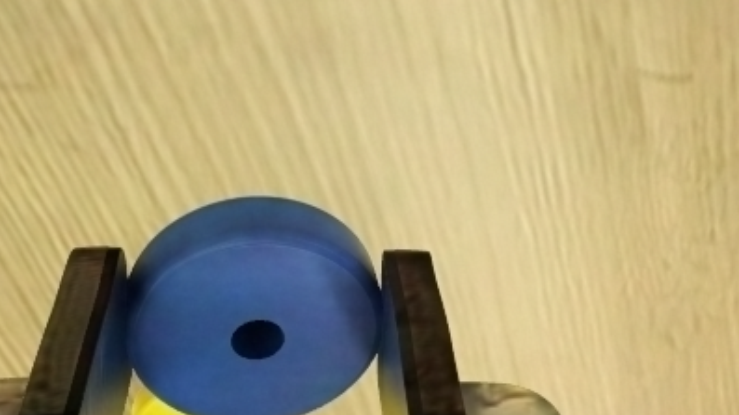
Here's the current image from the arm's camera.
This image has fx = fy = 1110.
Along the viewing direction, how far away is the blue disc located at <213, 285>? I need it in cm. 14.8 cm
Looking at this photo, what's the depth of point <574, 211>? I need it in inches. 11.4 in
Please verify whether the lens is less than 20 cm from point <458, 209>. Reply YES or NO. NO
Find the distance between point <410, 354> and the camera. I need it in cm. 13.5 cm
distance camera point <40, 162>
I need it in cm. 26.0 cm
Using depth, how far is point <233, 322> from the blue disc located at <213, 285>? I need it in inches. 0.3 in
